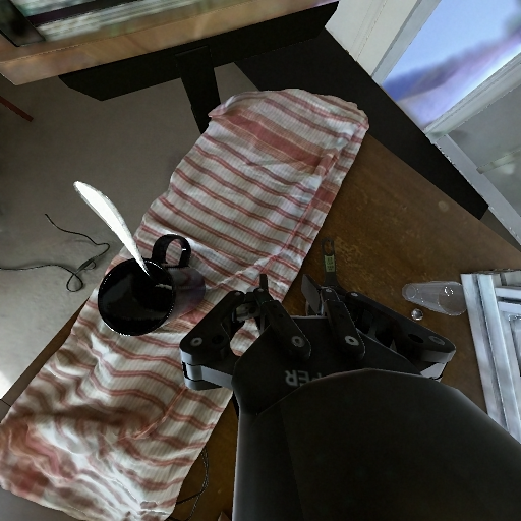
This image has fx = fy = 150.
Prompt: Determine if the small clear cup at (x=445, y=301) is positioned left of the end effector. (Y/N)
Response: N

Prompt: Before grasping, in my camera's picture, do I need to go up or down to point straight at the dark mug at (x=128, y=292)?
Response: down

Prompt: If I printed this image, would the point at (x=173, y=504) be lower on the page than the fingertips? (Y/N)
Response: Y

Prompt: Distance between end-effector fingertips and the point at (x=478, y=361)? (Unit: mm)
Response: 433

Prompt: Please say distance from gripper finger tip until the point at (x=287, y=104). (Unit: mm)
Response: 340

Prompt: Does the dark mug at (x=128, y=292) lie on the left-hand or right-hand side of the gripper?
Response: left

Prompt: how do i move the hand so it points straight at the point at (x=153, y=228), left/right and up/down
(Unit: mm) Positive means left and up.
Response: [206, 47]

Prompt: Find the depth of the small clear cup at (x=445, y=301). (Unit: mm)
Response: 251

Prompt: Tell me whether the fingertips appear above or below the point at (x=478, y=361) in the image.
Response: above

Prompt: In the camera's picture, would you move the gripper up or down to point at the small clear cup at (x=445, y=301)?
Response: down

